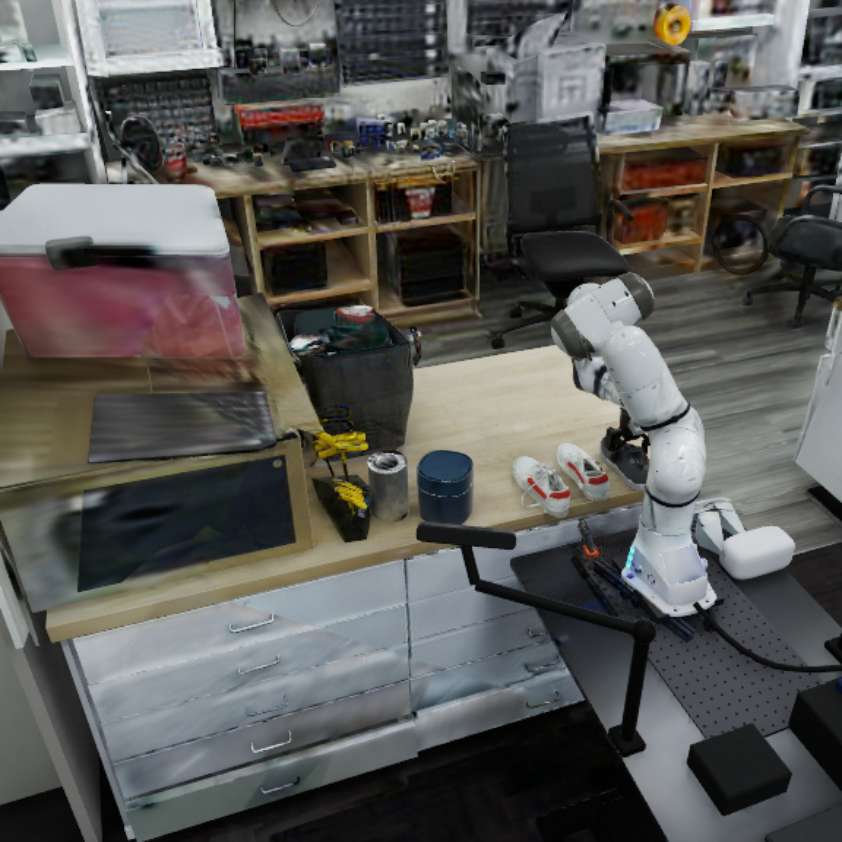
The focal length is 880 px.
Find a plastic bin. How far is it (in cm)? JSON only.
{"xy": [85, 279], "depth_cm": 209.1}
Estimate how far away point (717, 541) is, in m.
2.074
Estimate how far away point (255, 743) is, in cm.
229.6
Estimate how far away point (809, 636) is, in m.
1.922
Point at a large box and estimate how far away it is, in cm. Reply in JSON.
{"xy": [50, 502], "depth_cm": 181.0}
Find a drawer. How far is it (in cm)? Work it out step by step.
Pixel: (114, 645)
Opposite edges: (80, 661), (404, 580)
Size in the image = sqrt((404 - 80)^2 + (661 - 580)^2) = 334 px
True size ≈ 75.0 cm
Distance from the camera = focal length * true size / size in the image = 880 * 75.0 / 334 = 197.6 cm
